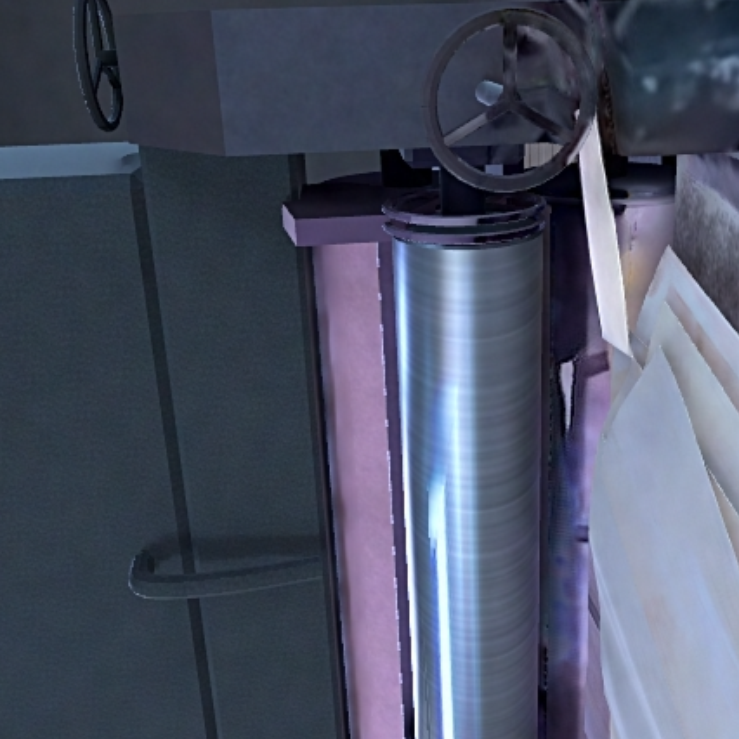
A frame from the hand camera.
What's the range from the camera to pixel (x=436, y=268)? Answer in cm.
109.7 centimeters
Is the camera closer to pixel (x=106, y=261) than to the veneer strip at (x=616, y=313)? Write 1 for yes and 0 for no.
0
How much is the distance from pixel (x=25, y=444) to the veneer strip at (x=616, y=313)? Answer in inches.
35.8 inches
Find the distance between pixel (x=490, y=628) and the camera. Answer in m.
1.290 meters
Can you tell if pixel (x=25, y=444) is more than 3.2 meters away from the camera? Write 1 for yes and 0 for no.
0
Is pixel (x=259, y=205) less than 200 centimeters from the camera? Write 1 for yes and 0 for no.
1
